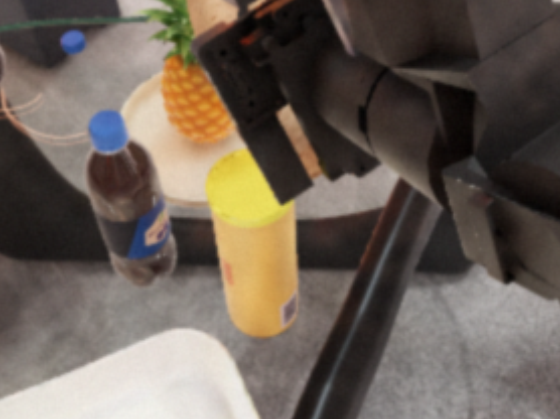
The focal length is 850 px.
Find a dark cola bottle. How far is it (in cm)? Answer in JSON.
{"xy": [129, 206], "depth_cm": 72.5}
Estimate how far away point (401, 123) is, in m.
0.319
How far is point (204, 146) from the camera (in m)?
0.947
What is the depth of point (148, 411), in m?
0.754
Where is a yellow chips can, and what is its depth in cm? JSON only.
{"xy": [246, 272], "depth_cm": 70.7}
